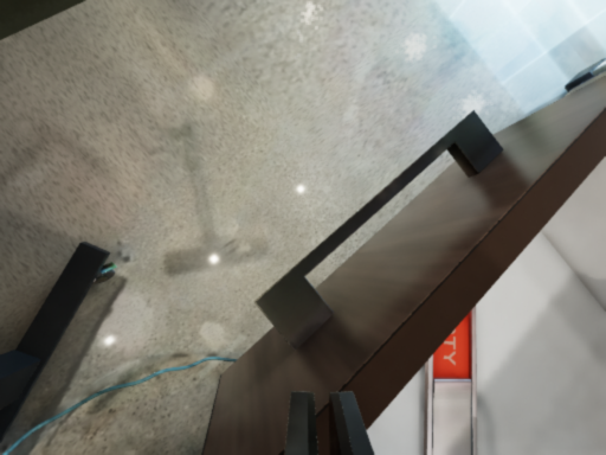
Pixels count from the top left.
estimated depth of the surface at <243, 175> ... 93 centimeters.
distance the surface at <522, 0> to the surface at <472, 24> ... 35 centimeters.
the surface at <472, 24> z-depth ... 123 centimeters.
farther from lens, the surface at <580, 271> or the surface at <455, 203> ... The surface at <580, 271>.
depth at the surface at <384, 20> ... 113 centimeters.
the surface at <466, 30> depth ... 121 centimeters.
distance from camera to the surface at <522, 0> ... 131 centimeters.
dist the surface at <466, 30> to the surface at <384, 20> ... 40 centimeters.
